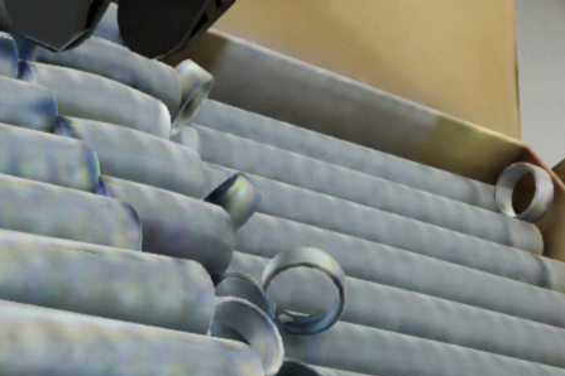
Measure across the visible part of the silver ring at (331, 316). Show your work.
True size ~ 1.9 cm
Edges: (292, 248), (319, 332)
Size in the image = sqrt((319 - 292)**2 + (332 - 248)**2) = 88 px
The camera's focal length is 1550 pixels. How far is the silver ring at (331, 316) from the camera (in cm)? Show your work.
Depth = focal length * true size / size in the image = 1550 * 1.9 / 88 = 33.5 cm
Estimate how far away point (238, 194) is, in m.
0.329
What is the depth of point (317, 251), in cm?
32.1
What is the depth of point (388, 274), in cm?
38.0
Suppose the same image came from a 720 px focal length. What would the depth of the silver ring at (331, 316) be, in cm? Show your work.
Depth = focal length * true size / size in the image = 720 * 1.9 / 88 = 15.5 cm
